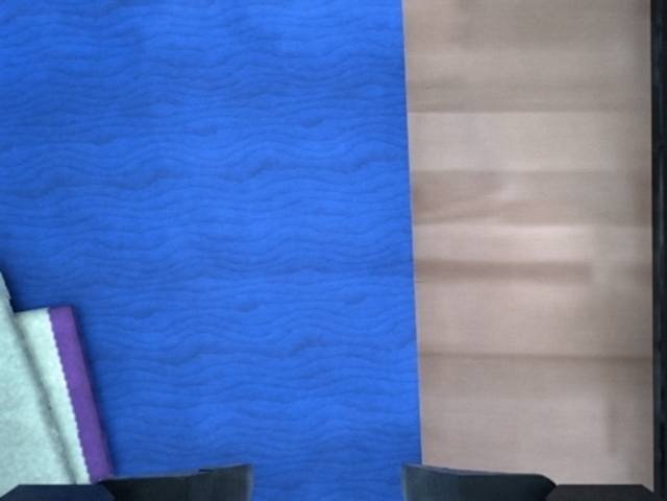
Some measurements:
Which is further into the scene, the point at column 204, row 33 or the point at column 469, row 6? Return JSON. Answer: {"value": "point at column 469, row 6"}
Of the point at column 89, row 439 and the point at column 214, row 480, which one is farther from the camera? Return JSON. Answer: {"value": "point at column 89, row 439"}
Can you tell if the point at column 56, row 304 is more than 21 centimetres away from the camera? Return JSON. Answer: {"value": true}
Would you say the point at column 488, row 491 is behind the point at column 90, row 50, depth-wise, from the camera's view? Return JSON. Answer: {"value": false}
